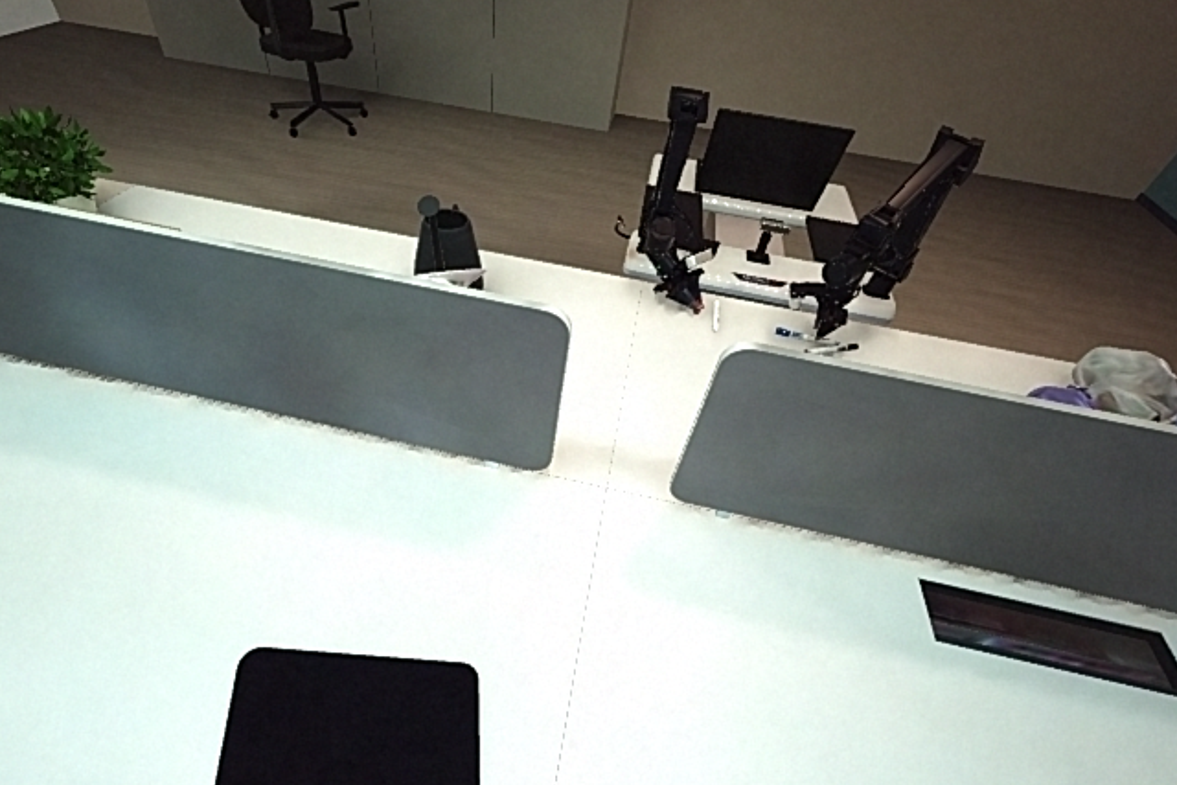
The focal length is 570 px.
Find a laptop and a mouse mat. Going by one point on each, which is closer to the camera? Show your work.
Laptop: pixel (753, 147), depth ≈ 167.6 cm
Mouse mat: pixel (311, 776), depth ≈ 64.8 cm
Comparison: 64.8 < 167.6
Closer to the camera: mouse mat
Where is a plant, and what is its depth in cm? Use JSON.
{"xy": [76, 188], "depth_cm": 136.2}
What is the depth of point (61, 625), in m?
0.741
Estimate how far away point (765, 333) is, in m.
1.332
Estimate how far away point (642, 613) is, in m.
0.824
